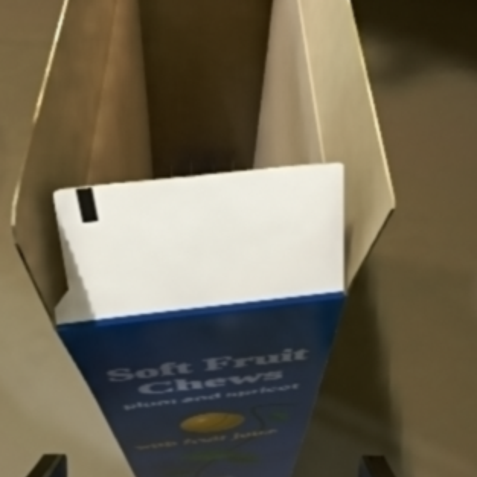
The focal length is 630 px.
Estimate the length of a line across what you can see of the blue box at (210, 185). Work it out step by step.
Real size ≈ 6.2 cm
Opposite edges: (29, 138), (382, 231)
Size in the image = √((382 - 29)² + (231 - 138)²) = 365 px
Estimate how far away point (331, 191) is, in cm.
10.9
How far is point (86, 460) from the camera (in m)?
0.31
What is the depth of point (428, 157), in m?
0.44
